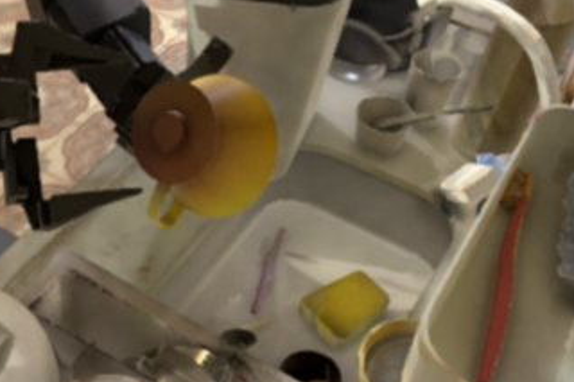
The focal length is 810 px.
<question>Could you tell me the width of the amber container at <198, 144>?</question>
<answer>I'd put it at 12.3 centimeters.</answer>
<question>Say the depth of the yellow sponge at <350, 309>.</question>
<answer>About 106.2 centimeters.</answer>
<question>Jaw opening for the yellow sponge at <350, 309>?</question>
<answer>I'd put it at 7.5 centimeters.</answer>
<question>distance from camera to the amber container at <198, 144>?</question>
<answer>The amber container at <198, 144> sits about 62.8 centimeters away.</answer>
